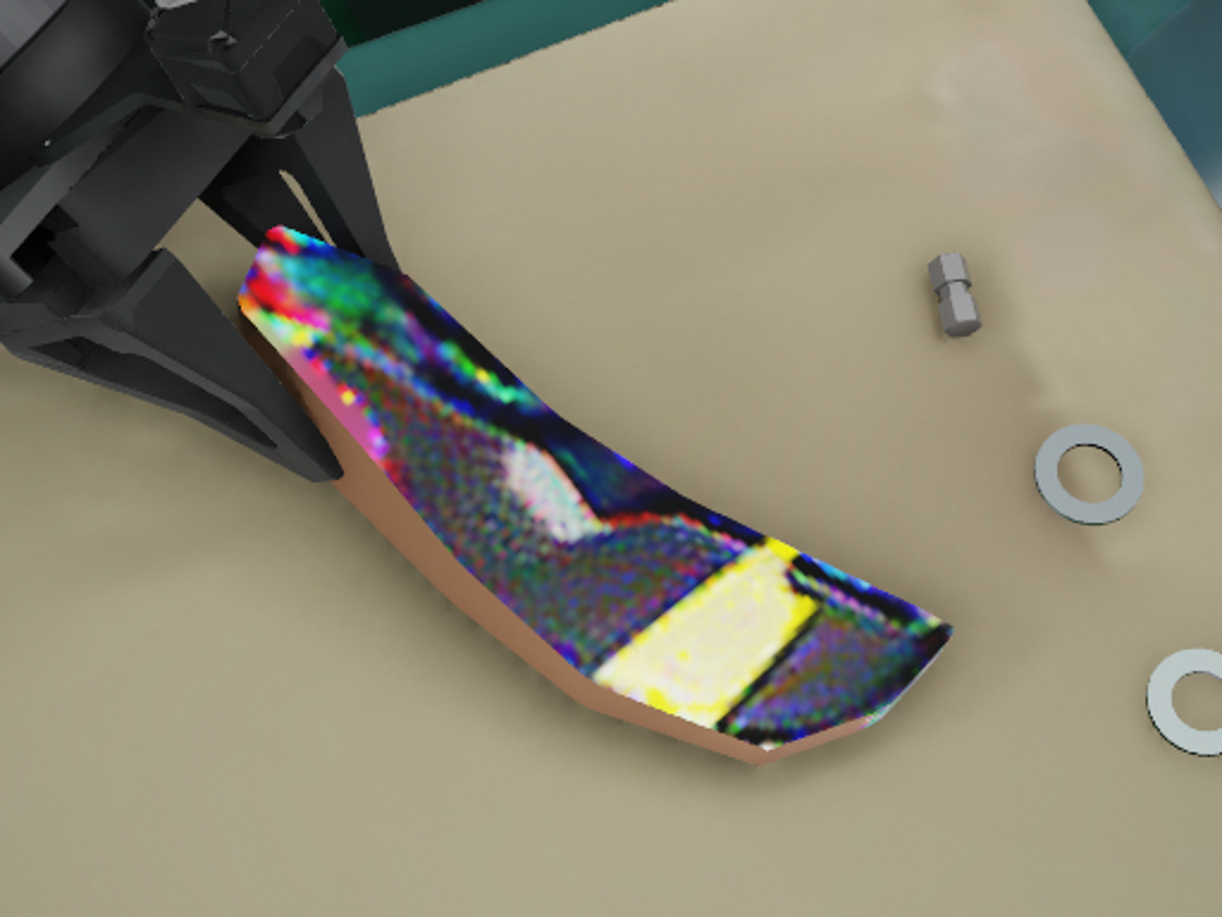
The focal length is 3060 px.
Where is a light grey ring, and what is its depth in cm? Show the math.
Pixel: (1046, 474)
Opposite edges: (1034, 475), (1143, 475)
Size in the image = 1143 - 1034 = 109 px
Physical size ≈ 2.7 cm
Depth = focal length * physical size / size in the image = 3060 * 2.7 / 109 = 75.8 cm
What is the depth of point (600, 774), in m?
0.70
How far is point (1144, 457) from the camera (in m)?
0.74
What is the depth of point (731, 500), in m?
0.73
